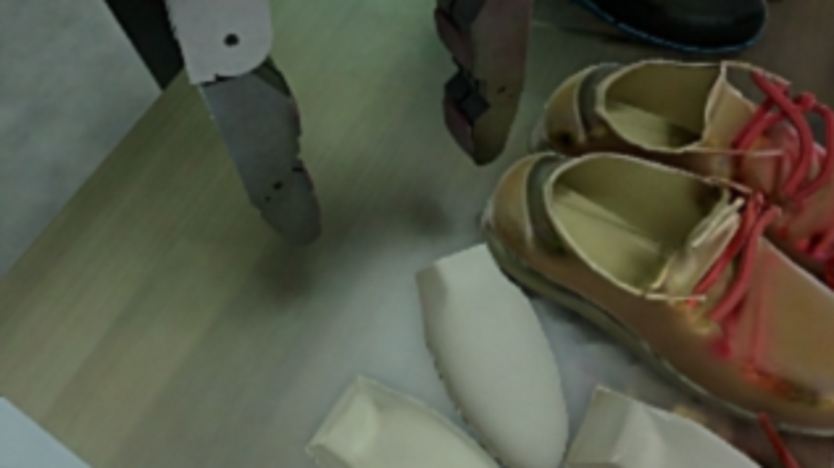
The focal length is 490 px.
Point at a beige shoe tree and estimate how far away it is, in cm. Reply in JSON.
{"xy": [477, 377], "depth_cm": 30.5}
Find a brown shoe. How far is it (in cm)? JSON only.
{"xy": [588, 209], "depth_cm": 35.9}
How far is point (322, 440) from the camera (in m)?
0.285
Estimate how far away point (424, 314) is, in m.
0.351
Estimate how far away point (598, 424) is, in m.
0.303
